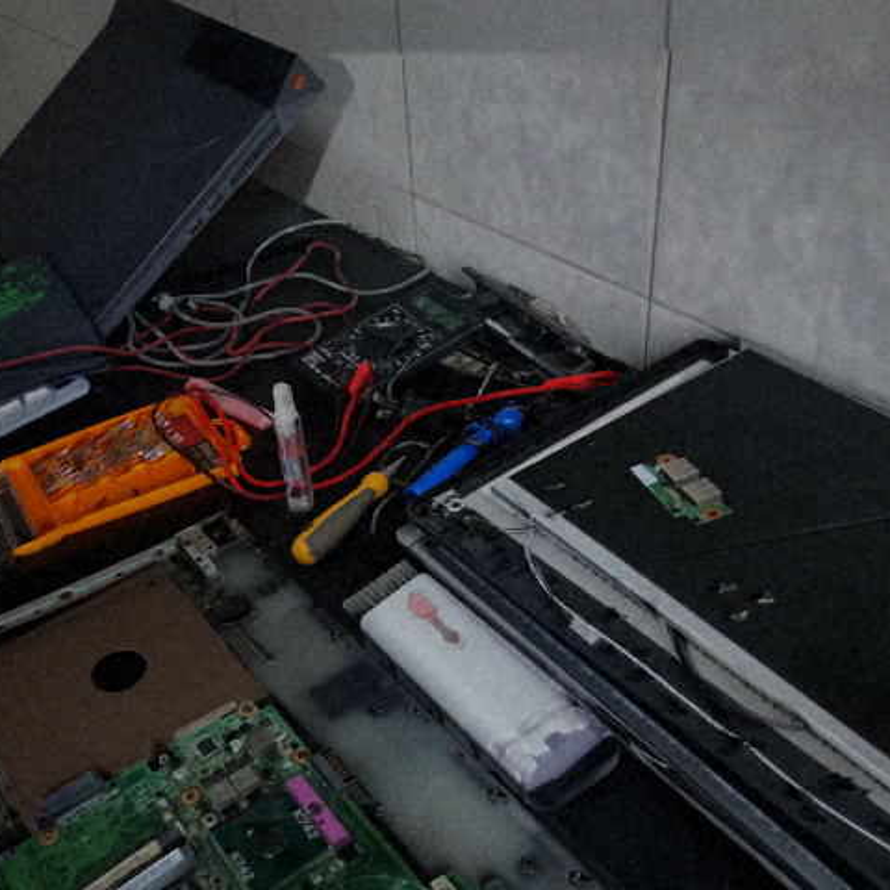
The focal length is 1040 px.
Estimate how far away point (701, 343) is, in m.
0.63
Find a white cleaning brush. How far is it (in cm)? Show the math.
Location: (455, 661)
Edge pixels: (415, 697), (486, 625)
Span in pixels = sqrt((486 - 415)^2 + (697 - 625)^2) = 101 px
Real span ≈ 4.8 cm
Depth = focal length * real span / span in pixels = 1040 * 4.8 / 101 = 49.4 cm
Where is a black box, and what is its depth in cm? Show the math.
Location: (165, 134)
Edge pixels: (37, 253), (236, 28)
Span in pixels = sqrt((236 - 37)^2 + (253 - 28)^2) = 300 px
Real span ≈ 24.3 cm
Depth = focal length * real span / span in pixels = 1040 * 24.3 / 300 = 84.2 cm
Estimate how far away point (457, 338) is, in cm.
69.2
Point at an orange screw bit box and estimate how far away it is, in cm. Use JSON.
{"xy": [112, 468], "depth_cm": 65.0}
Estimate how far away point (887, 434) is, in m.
0.53
